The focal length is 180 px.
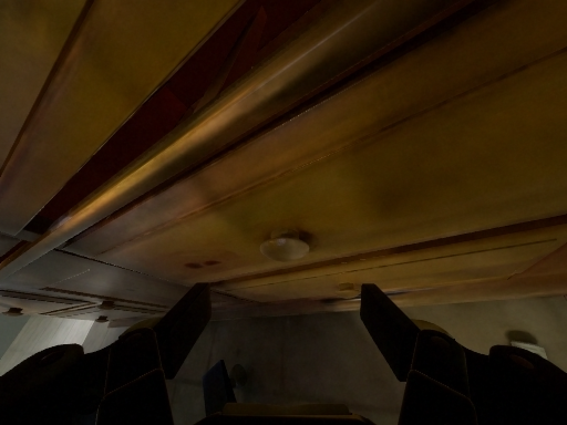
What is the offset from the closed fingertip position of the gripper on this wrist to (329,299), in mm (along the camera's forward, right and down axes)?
(378, 124, 187)

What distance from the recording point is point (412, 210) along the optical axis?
0.466 feet

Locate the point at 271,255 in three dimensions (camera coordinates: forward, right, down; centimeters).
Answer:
(16.1, -1.0, 3.7)

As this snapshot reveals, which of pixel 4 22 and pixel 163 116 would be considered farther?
pixel 163 116

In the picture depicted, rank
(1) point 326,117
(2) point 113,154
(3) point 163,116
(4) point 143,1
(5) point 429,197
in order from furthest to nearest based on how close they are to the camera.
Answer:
(3) point 163,116
(2) point 113,154
(5) point 429,197
(1) point 326,117
(4) point 143,1

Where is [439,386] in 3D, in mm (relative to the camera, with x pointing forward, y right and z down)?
(41, 35, 39)

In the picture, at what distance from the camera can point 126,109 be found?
91mm

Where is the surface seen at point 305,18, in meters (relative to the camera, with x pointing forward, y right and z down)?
(0.333, 0.039, -0.354)

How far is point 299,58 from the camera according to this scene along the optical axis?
0.226 feet

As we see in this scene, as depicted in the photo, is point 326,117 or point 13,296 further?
point 13,296

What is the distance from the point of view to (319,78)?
0.076m

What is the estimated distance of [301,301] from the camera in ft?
1.739

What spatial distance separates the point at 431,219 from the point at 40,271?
1.874ft

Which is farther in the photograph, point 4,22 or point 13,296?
point 13,296

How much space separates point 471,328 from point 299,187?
21.82 inches

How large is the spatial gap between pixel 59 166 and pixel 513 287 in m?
0.650

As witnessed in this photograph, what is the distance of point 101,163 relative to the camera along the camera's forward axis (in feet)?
0.972

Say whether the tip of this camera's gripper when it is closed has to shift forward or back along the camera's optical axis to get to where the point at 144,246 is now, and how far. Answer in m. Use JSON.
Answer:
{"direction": "forward", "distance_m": 0.081}

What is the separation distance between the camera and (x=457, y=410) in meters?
0.037

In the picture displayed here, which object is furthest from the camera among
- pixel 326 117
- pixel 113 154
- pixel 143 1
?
pixel 113 154

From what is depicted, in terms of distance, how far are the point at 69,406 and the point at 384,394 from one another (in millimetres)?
584

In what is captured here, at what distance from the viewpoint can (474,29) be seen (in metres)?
0.066

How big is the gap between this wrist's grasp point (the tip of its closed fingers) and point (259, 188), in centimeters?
6.8

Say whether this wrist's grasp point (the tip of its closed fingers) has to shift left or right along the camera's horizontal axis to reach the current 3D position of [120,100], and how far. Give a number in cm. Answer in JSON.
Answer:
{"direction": "left", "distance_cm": 7.9}

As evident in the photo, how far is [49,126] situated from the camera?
3.76 inches

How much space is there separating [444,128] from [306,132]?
0.222 feet

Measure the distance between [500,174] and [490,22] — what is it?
0.087 meters
